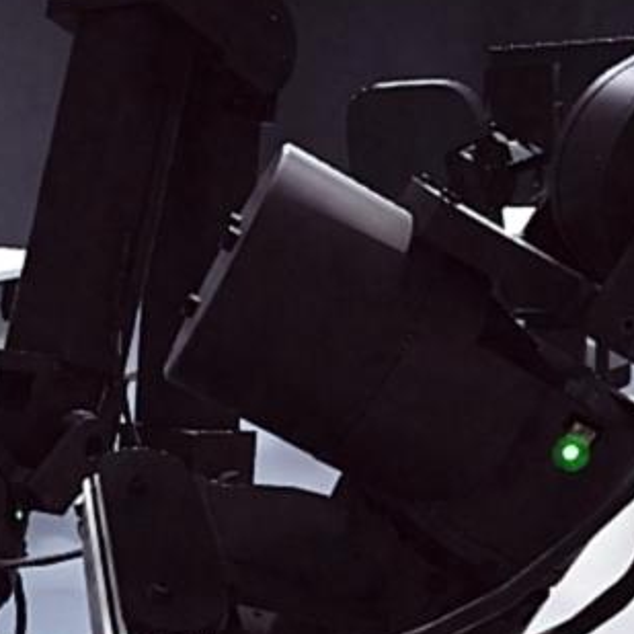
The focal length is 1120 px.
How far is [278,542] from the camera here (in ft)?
0.849

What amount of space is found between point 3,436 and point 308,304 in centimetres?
36.7

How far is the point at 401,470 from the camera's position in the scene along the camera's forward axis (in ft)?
0.836

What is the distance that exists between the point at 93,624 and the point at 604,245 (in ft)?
0.467

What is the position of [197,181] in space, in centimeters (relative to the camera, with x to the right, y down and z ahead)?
(-6.8, -7.7, 64.9)

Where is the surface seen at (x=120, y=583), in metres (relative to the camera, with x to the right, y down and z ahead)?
(-0.042, 0.057, 0.235)

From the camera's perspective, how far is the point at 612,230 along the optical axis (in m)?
0.247

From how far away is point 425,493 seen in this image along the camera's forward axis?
25.9 cm

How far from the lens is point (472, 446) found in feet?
0.815

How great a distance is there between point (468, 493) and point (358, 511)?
1.27 inches

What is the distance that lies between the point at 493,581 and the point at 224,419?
1.349 ft

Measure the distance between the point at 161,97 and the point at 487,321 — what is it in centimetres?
39.0

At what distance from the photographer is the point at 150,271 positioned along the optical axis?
0.666 meters

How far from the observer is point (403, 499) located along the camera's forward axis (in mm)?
267

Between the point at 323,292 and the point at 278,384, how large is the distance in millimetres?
23

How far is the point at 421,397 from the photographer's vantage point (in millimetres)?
245

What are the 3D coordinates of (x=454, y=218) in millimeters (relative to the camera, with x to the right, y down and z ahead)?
(30, -21, 247)

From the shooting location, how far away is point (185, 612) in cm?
22.9
